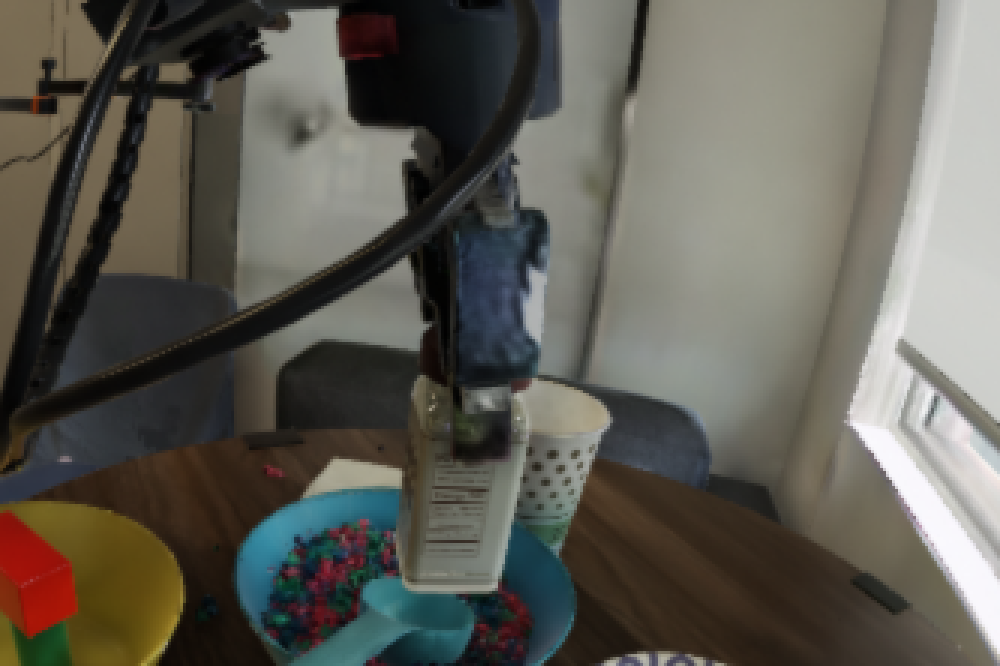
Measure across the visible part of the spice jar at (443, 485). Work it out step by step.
True span ≈ 4.7 cm
Endpoints: (402, 481), (516, 494)
Span in the image = √((516 − 402)² + (494 − 481)²) = 115 px
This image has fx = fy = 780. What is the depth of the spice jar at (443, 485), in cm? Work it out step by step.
Depth = focal length × true span / span in the image = 780 × 4.7 / 115 = 31.9 cm
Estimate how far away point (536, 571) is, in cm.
42.8
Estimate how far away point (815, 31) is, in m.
1.437
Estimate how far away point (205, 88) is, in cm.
77.0
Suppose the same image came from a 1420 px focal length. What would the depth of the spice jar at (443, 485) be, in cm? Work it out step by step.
Depth = focal length × true span / span in the image = 1420 × 4.7 / 115 = 58.0 cm
